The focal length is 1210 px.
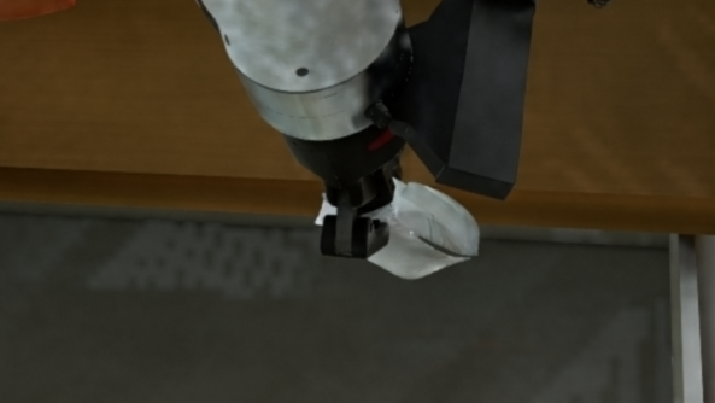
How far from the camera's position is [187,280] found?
1118mm

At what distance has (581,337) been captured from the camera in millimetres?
1013

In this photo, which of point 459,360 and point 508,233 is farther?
point 508,233

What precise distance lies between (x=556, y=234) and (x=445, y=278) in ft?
0.368

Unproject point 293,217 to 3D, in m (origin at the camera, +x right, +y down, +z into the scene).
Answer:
(-0.061, 0.016, 1.160)

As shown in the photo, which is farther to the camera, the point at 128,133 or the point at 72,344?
the point at 72,344

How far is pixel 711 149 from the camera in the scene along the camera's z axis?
805mm

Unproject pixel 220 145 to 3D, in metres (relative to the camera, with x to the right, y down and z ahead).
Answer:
(-0.101, -0.041, 0.884)

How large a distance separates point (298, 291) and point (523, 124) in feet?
1.128

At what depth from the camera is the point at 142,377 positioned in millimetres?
1022

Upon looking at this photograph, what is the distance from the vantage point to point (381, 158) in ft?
2.115

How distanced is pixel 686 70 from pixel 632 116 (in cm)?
4.9

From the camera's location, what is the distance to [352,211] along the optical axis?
2.208 feet

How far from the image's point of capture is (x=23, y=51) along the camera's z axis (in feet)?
2.842

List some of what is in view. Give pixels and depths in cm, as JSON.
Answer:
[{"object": "tissue", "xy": [452, 229], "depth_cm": 76.3}]

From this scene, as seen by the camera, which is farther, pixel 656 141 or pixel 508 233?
pixel 508 233

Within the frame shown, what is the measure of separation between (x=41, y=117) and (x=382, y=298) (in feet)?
1.132

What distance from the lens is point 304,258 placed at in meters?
1.128
